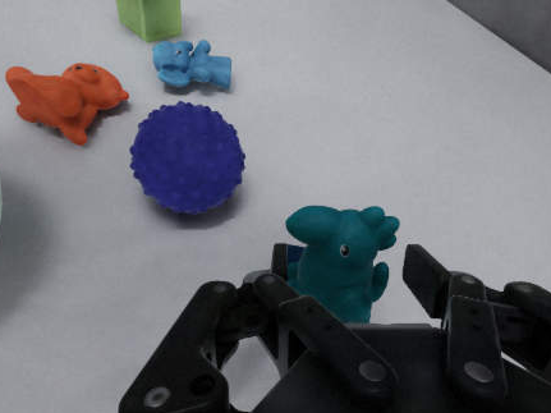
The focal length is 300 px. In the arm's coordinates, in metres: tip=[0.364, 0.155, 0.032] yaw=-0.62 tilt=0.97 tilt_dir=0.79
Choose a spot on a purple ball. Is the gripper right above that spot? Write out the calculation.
Purple ball: pixel (178, 165)
Spot straight below the gripper: (323, 278)
Gap right in the image ~ -0.103 m
Gap up in the image ~ 0.067 m
Image right, in the arm's axes = (cos(yaw), sin(yaw)) = (cos(-0.62), sin(-0.62)) = (0.814, -0.581)
Image up, in the arm's axes = (-sin(yaw), cos(yaw)) = (0.581, 0.814)
Move = gap right * image right + gap up * image up = -0.103 * (0.814, -0.581) + 0.067 * (0.581, 0.814) = (-0.045, 0.114) m
Target = tip + move = (0.364, 0.155) + (-0.045, 0.114) = (0.319, 0.269) m
Length of the move = sqrt((-0.045)**2 + 0.114**2) = 0.123 m
Lined up (within 0.02 m)? 0.123 >= 0.02, so no
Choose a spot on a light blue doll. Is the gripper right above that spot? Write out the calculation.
Light blue doll: pixel (182, 68)
Spot straight below the gripper: (323, 278)
Gap right in the image ~ -0.136 m
Gap up in the image ~ 0.252 m
Image right, in the arm's axes = (cos(yaw), sin(yaw)) = (cos(-0.62), sin(-0.62)) = (0.814, -0.581)
Image up, in the arm's axes = (-sin(yaw), cos(yaw)) = (0.581, 0.814)
Move = gap right * image right + gap up * image up = -0.136 * (0.814, -0.581) + 0.252 * (0.581, 0.814) = (0.036, 0.284) m
Target = tip + move = (0.364, 0.155) + (0.036, 0.284) = (0.400, 0.439) m
Length of the move = sqrt(0.036**2 + 0.284**2) = 0.286 m
Lined up (within 0.02 m)? 0.286 >= 0.02, so no
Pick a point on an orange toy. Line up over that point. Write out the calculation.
Orange toy: pixel (68, 110)
Spot straight below the gripper: (323, 278)
Gap right in the image ~ -0.201 m
Gap up in the image ~ 0.132 m
Image right, in the arm's axes = (cos(yaw), sin(yaw)) = (cos(-0.62), sin(-0.62)) = (0.814, -0.581)
Image up, in the arm's axes = (-sin(yaw), cos(yaw)) = (0.581, 0.814)
Move = gap right * image right + gap up * image up = -0.201 * (0.814, -0.581) + 0.132 * (0.581, 0.814) = (-0.087, 0.224) m
Target = tip + move = (0.364, 0.155) + (-0.087, 0.224) = (0.277, 0.379) m
Length of the move = sqrt((-0.087)**2 + 0.224**2) = 0.240 m
Lined up to begin with (within 0.02 m)? 0.240 >= 0.02, so no
